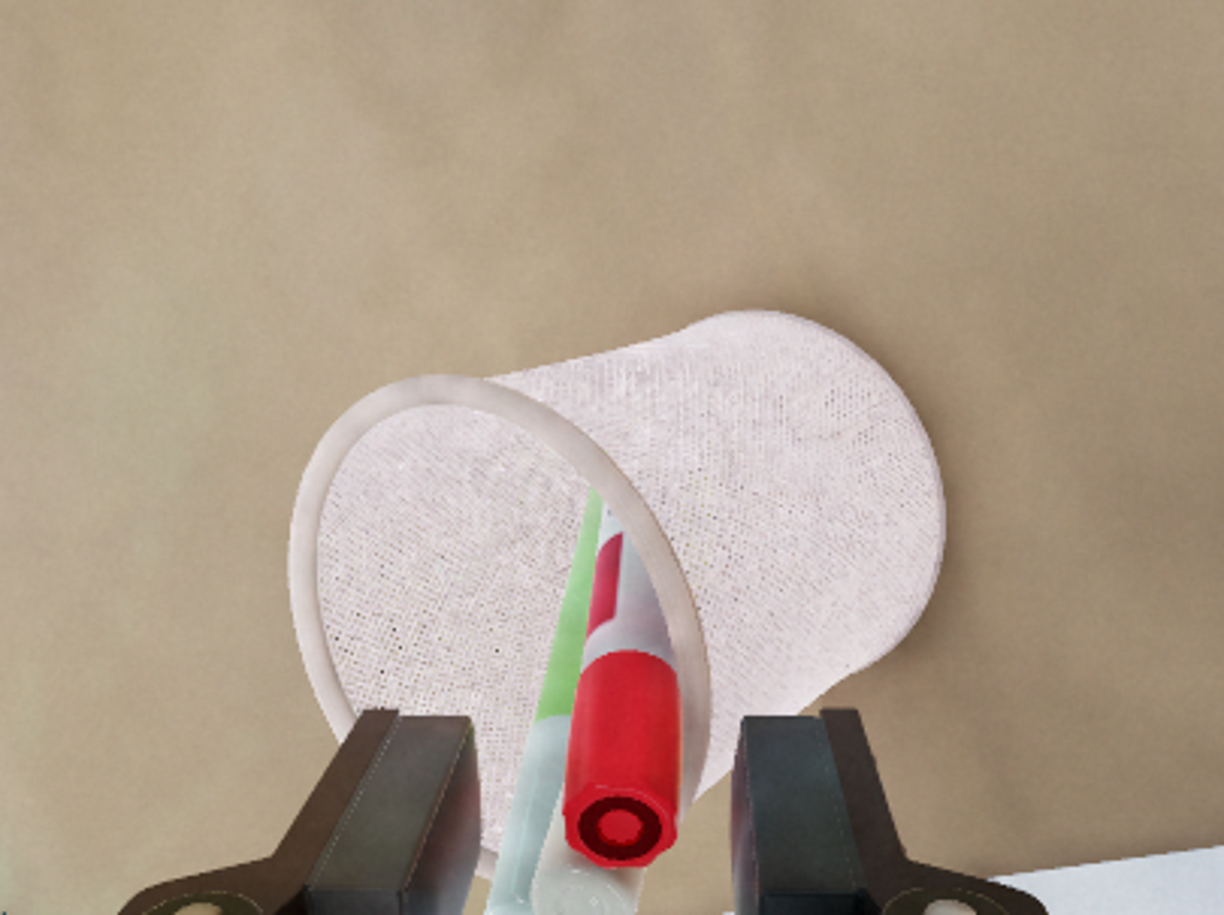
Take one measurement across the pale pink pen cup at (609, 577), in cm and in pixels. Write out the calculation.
Real span ≈ 12.6 cm
Edges: (308, 674), (939, 473)
Span in the image = sqrt((939 - 308)^2 + (674 - 473)^2) = 662 px
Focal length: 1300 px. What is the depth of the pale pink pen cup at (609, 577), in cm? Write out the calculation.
Distance from the camera = focal length * real span / span in the image = 1300 * 12.6 / 662 = 24.7 cm
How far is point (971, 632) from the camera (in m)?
0.268
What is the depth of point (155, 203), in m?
0.379
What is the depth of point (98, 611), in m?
0.459
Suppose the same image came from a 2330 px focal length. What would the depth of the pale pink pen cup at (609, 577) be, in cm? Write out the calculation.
Distance from the camera = focal length * real span / span in the image = 2330 * 12.6 / 662 = 44.3 cm
